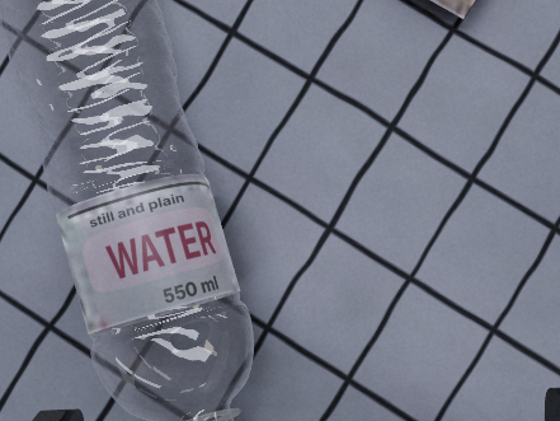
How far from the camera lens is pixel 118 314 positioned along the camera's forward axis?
0.262 metres

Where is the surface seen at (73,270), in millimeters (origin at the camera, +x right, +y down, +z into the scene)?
(-73, 21, 274)

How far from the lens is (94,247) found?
266mm

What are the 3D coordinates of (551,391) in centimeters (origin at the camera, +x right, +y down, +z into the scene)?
(4.8, 3.2, 13.7)

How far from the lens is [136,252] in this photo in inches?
10.37

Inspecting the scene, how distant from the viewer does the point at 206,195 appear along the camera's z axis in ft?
0.926

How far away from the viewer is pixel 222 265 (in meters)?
0.276

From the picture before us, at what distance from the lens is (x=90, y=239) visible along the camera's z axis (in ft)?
0.873

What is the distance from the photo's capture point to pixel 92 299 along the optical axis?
0.875 ft

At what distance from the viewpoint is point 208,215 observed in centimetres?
27.8

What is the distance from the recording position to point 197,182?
278 mm
